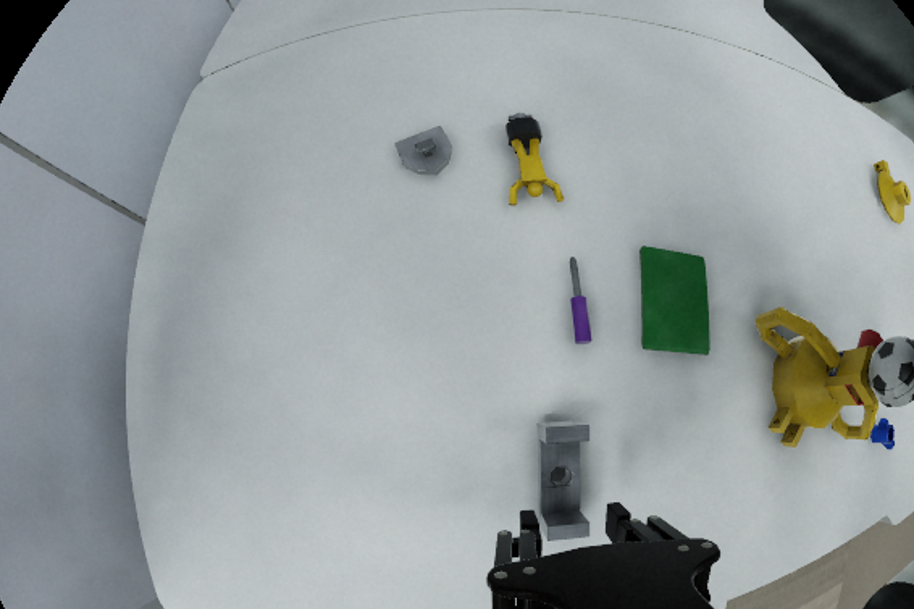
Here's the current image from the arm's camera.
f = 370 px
to point at the shield at (425, 157) how must the gripper move in left right and up down
No need to be exact. Reply in plain English.
Move 3 inches to the left and 9 inches up.
Where does the yellow curved segmented bar at (779, 314) sit laterally compared with the fingertips? No need to be exact. Reply in plain English.
6 inches to the right to line up with the yellow curved segmented bar at (779, 314).
Find the gripper-frame vertical offset from the pointing axis to the yellow curved segmented bar at (779, 314). No need to be exact. Reply in plain English.
Looks like 5 inches up.
For alignment with the panel at (677, 307), what lateral step should the arm take? No need to be exact. Reply in plain English.
Looks like 3 inches to the right.
